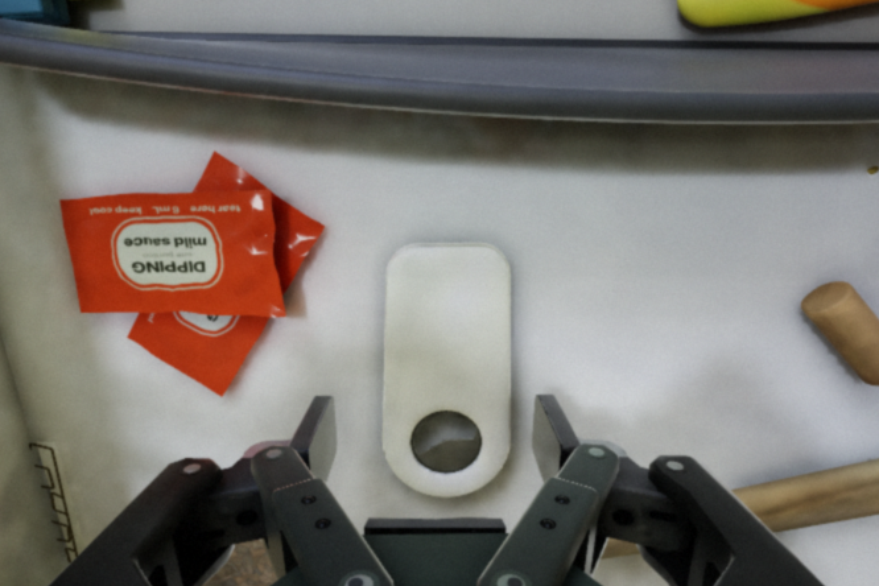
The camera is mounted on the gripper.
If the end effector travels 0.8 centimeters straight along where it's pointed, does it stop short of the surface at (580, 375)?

yep

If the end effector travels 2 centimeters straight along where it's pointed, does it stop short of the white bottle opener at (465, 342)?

nope

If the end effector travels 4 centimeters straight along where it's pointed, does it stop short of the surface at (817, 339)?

nope

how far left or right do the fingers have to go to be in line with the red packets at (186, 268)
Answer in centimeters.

Best guess: 8.5 centimeters left.

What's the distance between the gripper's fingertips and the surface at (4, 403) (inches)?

Roughly 6.5 inches.

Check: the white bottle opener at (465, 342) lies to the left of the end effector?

nope

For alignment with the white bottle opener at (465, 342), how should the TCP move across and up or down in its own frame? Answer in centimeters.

You'd move 1.1 centimeters right and 2.4 centimeters up.

